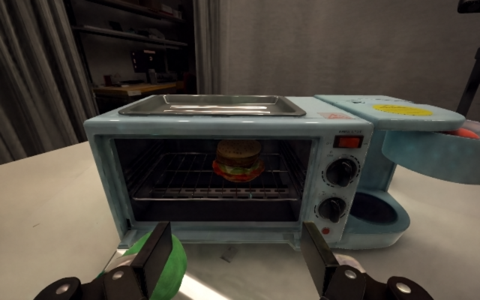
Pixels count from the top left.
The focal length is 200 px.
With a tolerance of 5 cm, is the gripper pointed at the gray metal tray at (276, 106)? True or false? false
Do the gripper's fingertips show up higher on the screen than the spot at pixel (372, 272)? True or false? true
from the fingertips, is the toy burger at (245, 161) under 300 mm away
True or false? true
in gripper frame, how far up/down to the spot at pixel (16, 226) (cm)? down 12 cm
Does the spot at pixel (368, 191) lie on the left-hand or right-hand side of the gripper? right
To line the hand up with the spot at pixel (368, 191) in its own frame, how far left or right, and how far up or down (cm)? right 25 cm; down 8 cm
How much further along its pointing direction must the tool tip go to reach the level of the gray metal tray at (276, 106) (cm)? 22 cm
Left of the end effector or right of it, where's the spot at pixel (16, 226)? left
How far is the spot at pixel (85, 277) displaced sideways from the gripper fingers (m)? left 0.20 m
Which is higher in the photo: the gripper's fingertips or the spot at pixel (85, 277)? the gripper's fingertips
